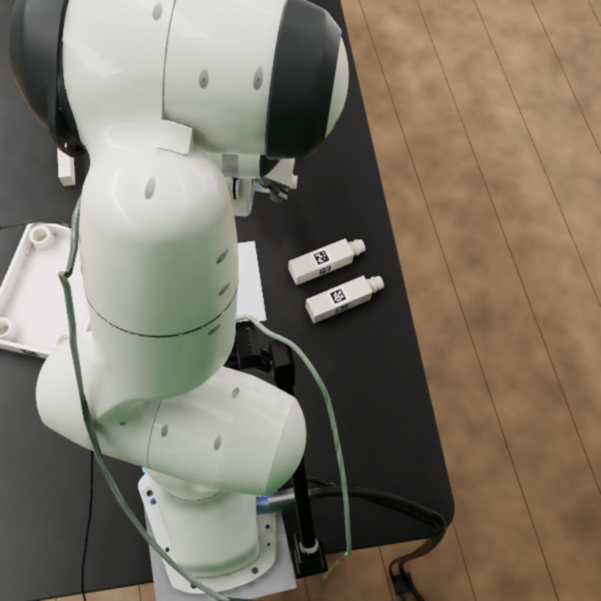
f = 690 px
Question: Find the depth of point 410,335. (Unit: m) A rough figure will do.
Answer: 1.09 m.

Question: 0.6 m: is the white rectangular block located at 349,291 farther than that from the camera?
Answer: Yes.

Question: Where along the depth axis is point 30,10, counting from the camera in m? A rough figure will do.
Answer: 0.41 m.

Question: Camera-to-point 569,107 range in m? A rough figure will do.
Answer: 2.17 m.

